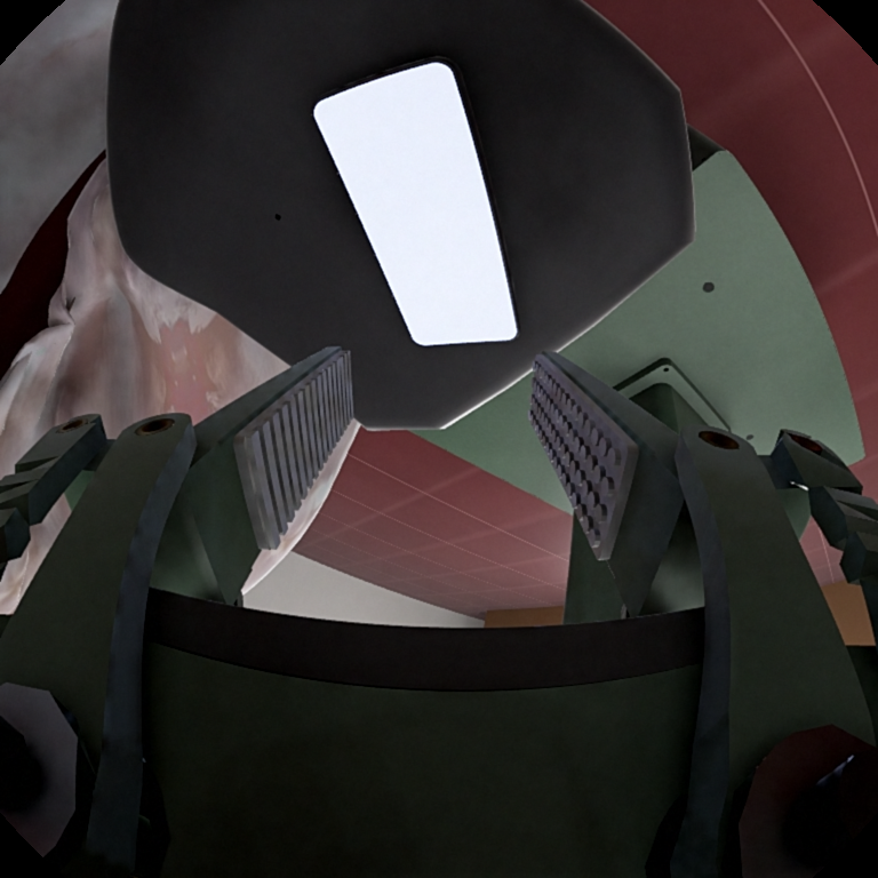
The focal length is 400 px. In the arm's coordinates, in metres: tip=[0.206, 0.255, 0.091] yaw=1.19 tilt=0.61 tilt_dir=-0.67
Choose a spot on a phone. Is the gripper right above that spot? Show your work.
Phone: pixel (440, 264)
Where the gripper would land: (484, 236)
Gap right in the image ≈ -0.022 m
Gap up in the image ≈ -0.021 m
Image right, in the arm's axes = (cos(yaw), sin(yaw)) = (cos(1.19), sin(1.19)) = (0.372, 0.928)
Image up, in the arm's axes = (-sin(yaw), cos(yaw)) = (-0.928, 0.372)
Move = gap right × image right + gap up × image up = -0.022 × (0.372, 0.928) + (-0.021) × (-0.928, 0.372) = (0.011, -0.028) m
New position = tip + move = (0.206, 0.255) + (0.011, -0.028) = (0.217, 0.227) m
Length of the move = √(0.011² + (-0.028)²) = 0.030 m
Lined up (within 0.02 m)? 0.030 ≥ 0.02, so no
